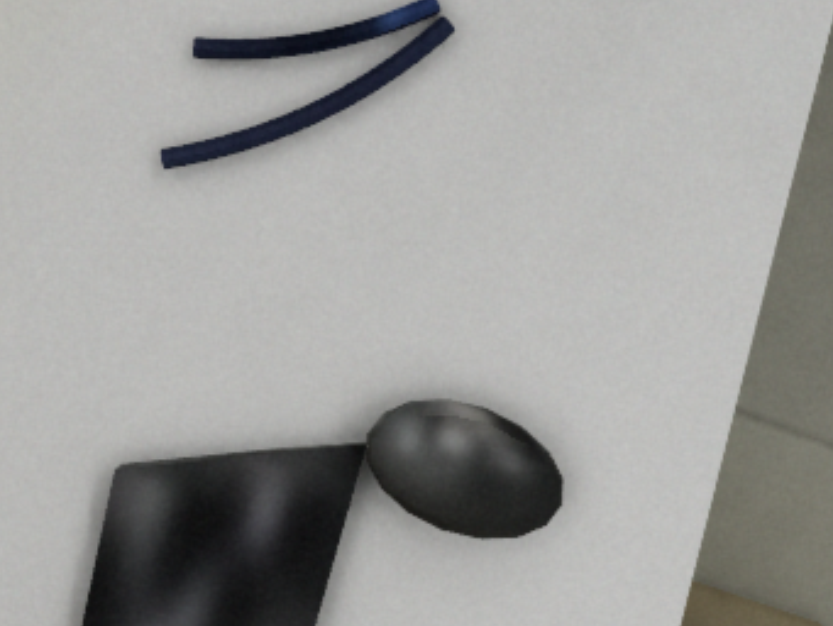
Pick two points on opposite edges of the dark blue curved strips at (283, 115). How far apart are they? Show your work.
Real size ~ 14.5 cm
Endpoints: (173, 168), (449, 36)
Size in pixels = sqrt((449 - 173)**2 + (168 - 36)**2) = 306 px
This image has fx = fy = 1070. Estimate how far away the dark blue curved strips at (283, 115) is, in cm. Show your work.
Distance = focal length * real size / size in pixels = 1070 * 14.5 / 306 = 50.7 cm
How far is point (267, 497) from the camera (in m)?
0.50
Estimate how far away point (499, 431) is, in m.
0.48
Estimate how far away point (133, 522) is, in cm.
50.2
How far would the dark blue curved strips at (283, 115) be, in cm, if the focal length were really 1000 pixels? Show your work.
Distance = focal length * real size / size in pixels = 1000 * 14.5 / 306 = 47.4 cm
